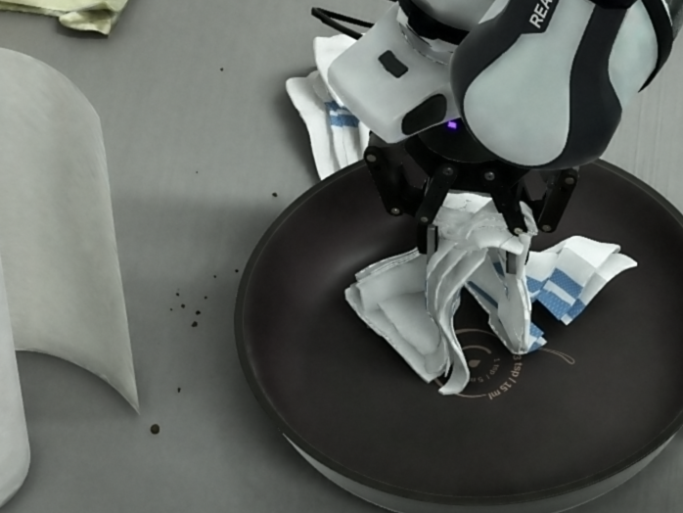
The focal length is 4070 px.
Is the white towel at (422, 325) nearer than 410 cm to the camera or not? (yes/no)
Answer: Yes
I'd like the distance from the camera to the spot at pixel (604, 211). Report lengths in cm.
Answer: 269 cm
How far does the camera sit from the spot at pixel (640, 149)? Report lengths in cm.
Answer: 276 cm
